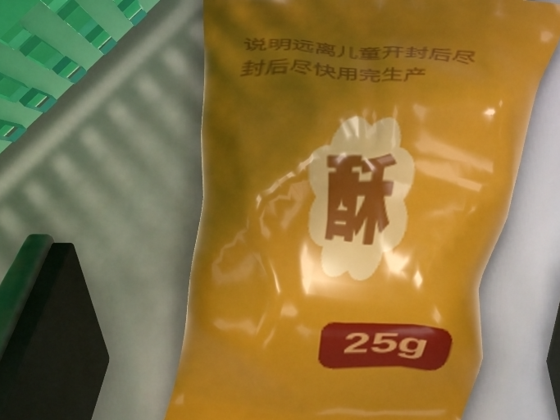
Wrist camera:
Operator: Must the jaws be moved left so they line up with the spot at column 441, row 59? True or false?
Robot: false
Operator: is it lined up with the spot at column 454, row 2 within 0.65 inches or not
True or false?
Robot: false
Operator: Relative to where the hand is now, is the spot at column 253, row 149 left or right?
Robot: left
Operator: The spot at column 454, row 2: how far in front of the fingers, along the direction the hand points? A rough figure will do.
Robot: 2 inches
